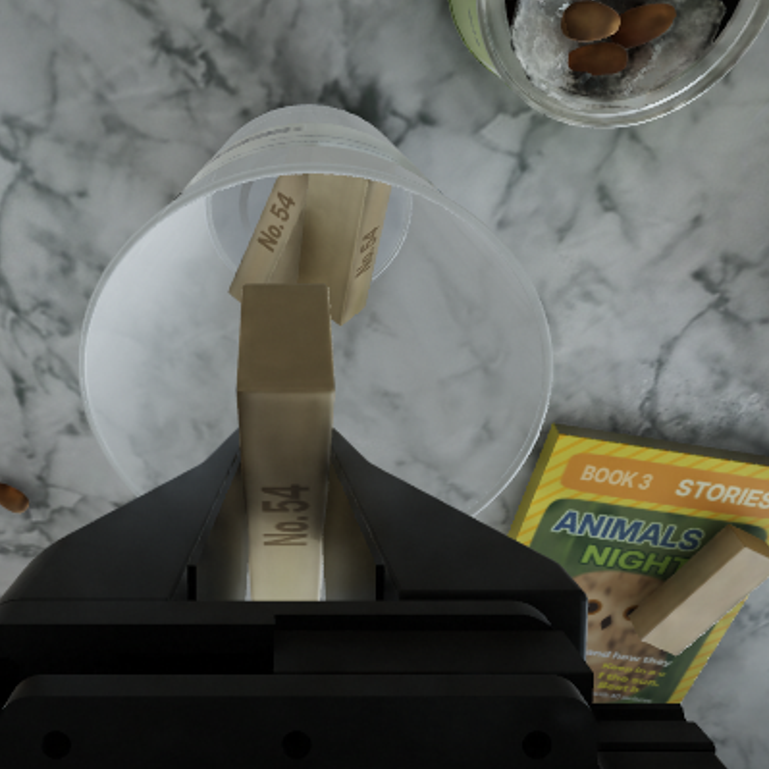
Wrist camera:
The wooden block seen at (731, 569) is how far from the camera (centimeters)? 35.9
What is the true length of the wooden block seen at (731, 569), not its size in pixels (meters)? 0.077
